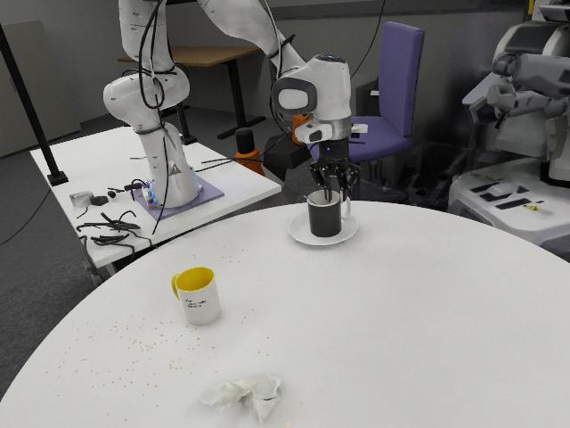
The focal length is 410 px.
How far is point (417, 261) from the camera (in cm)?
97.8
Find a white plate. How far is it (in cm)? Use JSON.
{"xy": [298, 228], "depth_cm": 115.1}
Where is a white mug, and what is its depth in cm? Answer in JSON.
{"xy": [205, 308], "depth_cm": 84.3}
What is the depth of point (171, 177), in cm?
122.9
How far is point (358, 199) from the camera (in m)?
2.425
